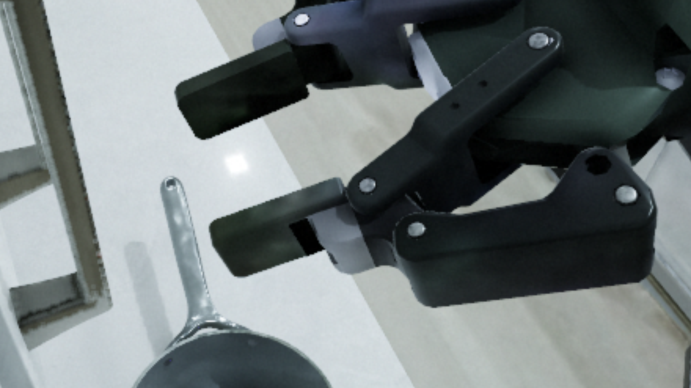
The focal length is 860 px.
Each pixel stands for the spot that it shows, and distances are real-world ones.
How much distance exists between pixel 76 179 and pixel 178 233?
0.66 meters

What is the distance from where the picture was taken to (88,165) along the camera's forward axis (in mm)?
1064

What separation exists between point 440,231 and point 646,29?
74 mm

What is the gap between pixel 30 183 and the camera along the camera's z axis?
0.985ft

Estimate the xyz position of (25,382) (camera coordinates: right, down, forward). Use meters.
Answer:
(-0.094, 0.056, 0.247)

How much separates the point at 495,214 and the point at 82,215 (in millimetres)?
113

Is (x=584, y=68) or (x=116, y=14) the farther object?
(x=116, y=14)

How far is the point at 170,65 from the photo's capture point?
1191 millimetres

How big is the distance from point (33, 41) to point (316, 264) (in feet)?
2.71

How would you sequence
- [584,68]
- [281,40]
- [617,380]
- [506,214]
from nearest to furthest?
[506,214], [584,68], [281,40], [617,380]

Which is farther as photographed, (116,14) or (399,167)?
(116,14)

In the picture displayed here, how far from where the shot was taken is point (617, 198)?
19.7 centimetres

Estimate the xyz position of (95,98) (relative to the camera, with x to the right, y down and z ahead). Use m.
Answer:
(-0.341, -0.131, 1.138)

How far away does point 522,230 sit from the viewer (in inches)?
7.81

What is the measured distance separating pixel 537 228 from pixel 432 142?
3.5 cm

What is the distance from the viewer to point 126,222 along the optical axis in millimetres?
1014

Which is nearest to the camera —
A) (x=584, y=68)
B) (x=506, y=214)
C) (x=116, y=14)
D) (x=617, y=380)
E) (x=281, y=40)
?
(x=506, y=214)

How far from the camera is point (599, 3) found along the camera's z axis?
0.763 ft

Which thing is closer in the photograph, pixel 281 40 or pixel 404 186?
pixel 404 186

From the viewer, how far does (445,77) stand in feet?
0.77

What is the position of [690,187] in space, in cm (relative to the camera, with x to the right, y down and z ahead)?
(74.0, -1.5, 192.9)

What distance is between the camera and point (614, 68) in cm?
22.0

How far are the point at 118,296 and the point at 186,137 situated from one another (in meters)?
0.25
